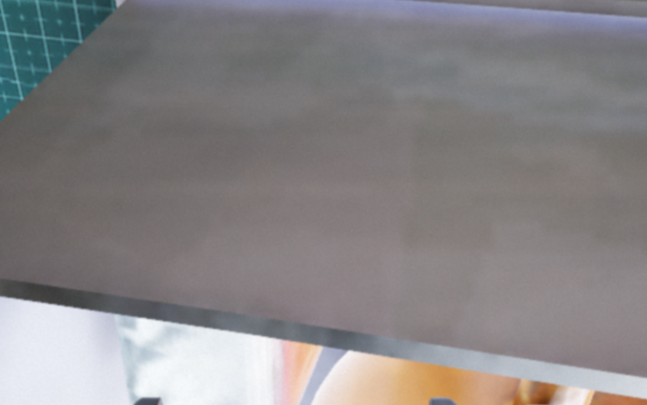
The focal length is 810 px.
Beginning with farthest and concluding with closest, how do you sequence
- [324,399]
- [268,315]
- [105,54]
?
[324,399]
[105,54]
[268,315]

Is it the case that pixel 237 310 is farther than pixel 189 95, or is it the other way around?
pixel 189 95

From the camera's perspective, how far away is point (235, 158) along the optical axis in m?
0.108

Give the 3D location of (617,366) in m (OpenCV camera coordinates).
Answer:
(0.029, 0.016, 0.079)

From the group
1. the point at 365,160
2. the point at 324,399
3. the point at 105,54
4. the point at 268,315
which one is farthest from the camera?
the point at 324,399

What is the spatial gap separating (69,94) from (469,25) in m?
0.067

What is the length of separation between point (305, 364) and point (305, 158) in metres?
0.054

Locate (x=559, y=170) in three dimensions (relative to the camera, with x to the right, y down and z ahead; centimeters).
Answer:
(3.1, -0.4, 10.5)

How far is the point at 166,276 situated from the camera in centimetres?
9.0

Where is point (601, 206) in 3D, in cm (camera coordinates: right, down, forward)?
(3.4, 0.0, 9.9)

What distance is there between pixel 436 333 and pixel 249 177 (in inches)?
1.36

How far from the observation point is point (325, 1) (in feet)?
0.479

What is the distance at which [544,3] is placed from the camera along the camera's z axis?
0.450 feet

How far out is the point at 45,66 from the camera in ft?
0.683

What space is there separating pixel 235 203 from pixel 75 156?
2.5 centimetres

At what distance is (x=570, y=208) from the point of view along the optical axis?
98 millimetres

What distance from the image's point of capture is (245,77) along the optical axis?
125 mm

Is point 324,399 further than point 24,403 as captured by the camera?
Yes

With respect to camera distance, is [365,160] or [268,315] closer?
[268,315]

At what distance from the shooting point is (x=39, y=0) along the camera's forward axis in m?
0.196

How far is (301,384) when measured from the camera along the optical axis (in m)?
0.148

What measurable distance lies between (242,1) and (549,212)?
7.5cm
